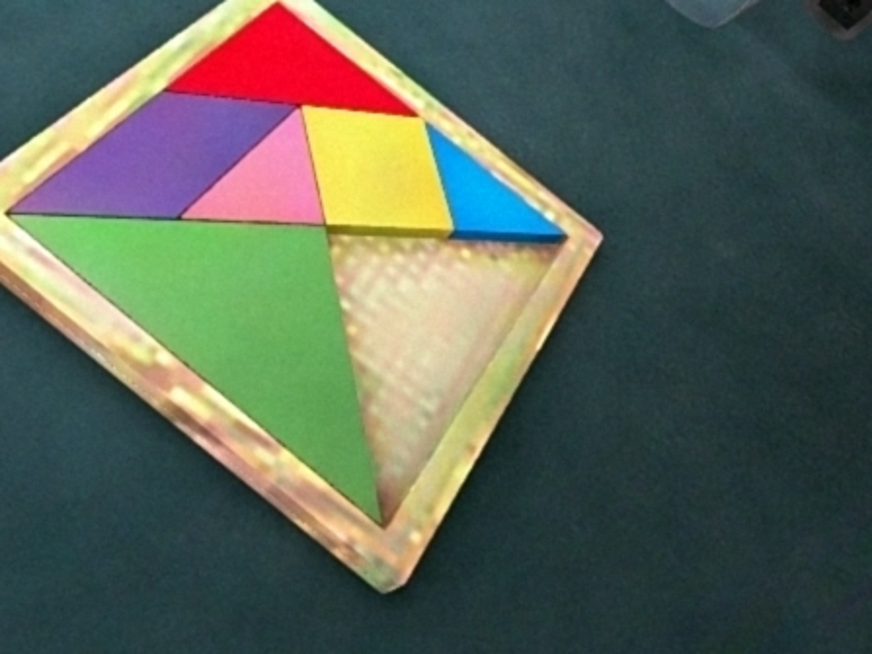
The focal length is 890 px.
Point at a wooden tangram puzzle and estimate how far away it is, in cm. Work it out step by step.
Position in the image: (459, 311)
Endpoints: (97, 92), (499, 419)
Apparent size = sqrt((499 - 97)^2 + (419 - 92)^2) = 518 px
Actual size: about 11.8 cm
Depth = focal length * actual size / apparent size = 890 * 11.8 / 518 = 20.3 cm
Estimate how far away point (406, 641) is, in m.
0.177
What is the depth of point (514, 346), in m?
0.215
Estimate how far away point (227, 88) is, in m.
0.220
